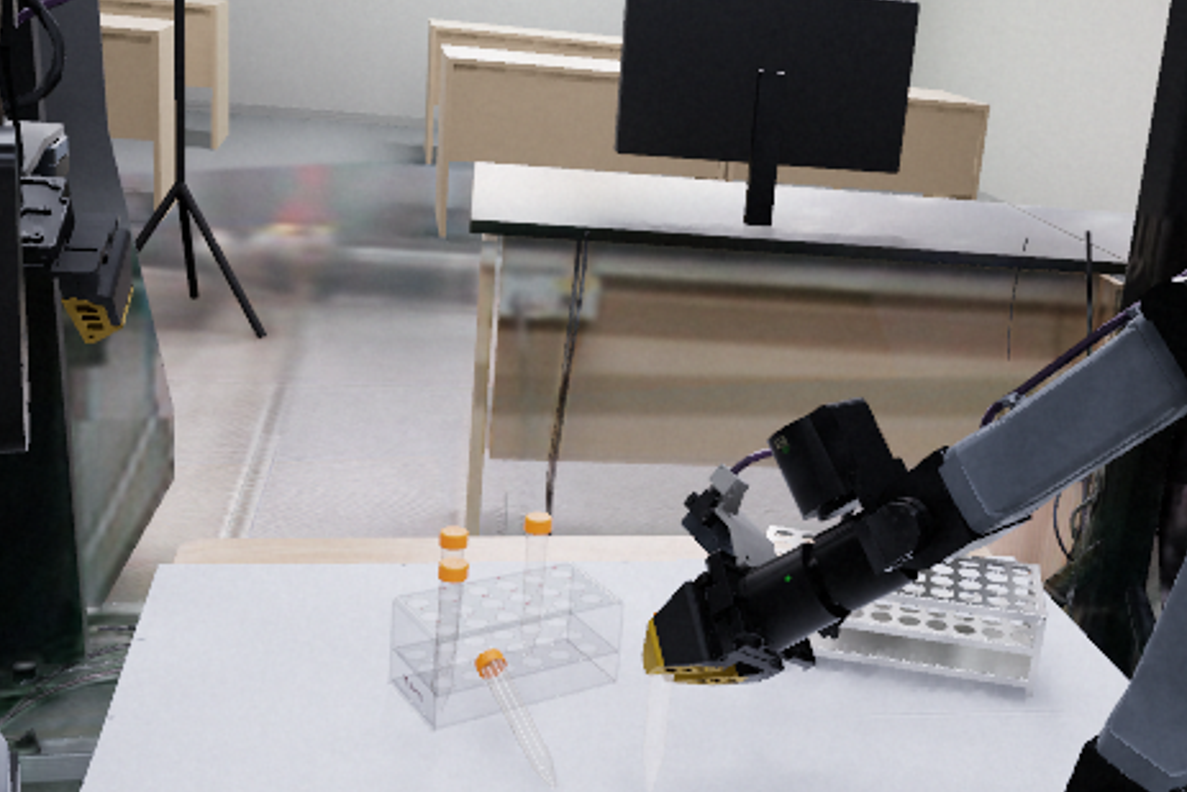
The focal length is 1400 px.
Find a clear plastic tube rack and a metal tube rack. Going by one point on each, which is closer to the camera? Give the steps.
Clear plastic tube rack: pixel (408, 657), depth: about 102.2 cm
Metal tube rack: pixel (952, 642), depth: about 115.0 cm
Depths: 102.2 < 115.0
Closer: clear plastic tube rack
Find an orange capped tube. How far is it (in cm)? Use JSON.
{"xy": [521, 729], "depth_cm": 97.5}
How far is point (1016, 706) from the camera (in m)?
1.140
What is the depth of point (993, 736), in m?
1.088
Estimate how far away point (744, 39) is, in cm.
250.4
